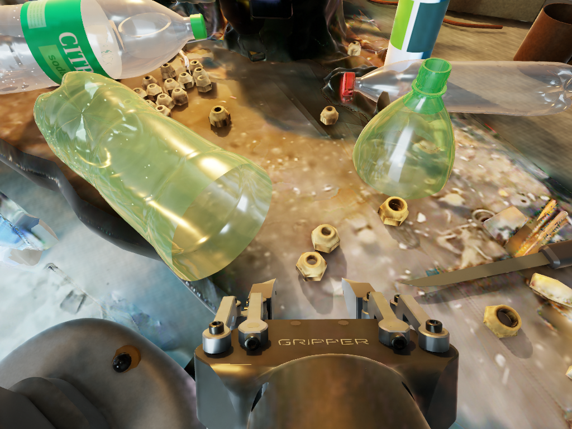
In the wrist camera image, the vertical offset of the large brass nut at <492, 320> from the gripper's pointing line is 4.0 centimetres down.
With the gripper as reference, the large brass nut at <492, 320> sits to the right.
The fingertips would come level with the dark handled knife at <558, 259> after a forward move of 5.5 centimetres.
To point straight at point <570, 300>, the robot's hand shifts in its camera picture down.
Ignoring sideways offset, the brass nut at <320, 266> is ahead of the fingertips along the gripper's pointing direction by 4.4 centimetres.
The gap between the jaw tips and point <322, 235> is about 6.8 centimetres.
In the gripper's forward direction, the gap from the tips to the large brass nut at <492, 320> measures 2.6 centimetres.
